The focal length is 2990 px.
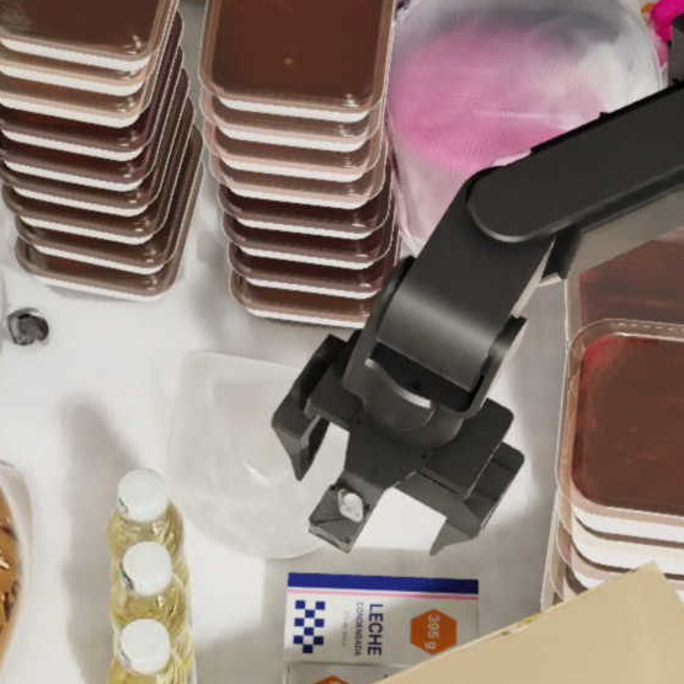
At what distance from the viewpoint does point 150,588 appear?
1719 millimetres

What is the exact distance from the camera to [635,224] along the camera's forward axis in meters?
1.61

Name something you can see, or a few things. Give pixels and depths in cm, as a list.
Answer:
- tub [266, 35]: 185.5 cm
- white blue carton [406, 628]: 180.3 cm

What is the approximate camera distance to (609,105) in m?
1.93

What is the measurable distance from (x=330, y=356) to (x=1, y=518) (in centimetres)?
26.1

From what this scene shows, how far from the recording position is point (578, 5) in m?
1.94

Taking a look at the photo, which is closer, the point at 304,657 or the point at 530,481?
the point at 304,657

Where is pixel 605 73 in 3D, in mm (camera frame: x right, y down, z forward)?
(171, -174, 1938)

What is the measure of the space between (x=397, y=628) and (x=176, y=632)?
0.14 m

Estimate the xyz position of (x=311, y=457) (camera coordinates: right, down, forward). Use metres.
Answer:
(-0.017, 0.066, 1.721)

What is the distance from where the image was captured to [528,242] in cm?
157.3

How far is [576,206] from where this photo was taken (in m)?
1.58

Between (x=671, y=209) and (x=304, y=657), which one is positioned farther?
(x=304, y=657)

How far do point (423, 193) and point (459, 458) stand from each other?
32.7 cm

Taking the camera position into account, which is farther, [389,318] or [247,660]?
[247,660]

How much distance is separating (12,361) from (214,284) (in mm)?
147

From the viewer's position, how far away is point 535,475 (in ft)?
6.42

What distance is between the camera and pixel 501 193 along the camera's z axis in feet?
5.17
